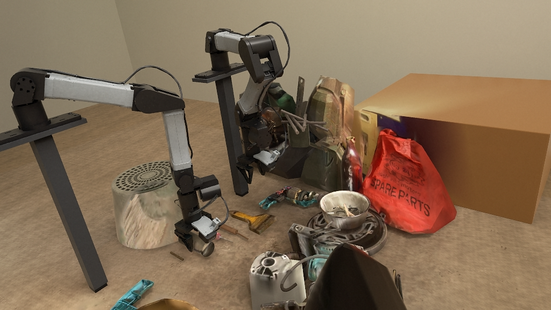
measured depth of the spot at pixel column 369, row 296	2.2 ft
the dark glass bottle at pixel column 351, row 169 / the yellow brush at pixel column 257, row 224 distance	1.2 ft
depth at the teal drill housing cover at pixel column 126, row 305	3.3 ft
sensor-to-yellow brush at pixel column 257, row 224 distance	4.3 ft
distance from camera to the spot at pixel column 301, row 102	4.4 ft
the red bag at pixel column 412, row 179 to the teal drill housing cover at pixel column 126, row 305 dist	3.1 ft
